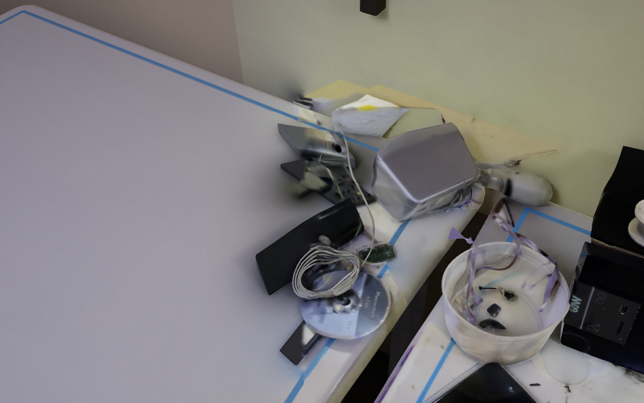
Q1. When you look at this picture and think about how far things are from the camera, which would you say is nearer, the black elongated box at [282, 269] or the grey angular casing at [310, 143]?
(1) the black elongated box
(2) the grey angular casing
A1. 1

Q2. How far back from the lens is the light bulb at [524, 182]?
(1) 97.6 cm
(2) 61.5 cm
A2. 1

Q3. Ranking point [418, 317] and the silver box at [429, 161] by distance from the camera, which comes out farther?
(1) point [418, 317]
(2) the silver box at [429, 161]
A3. 1

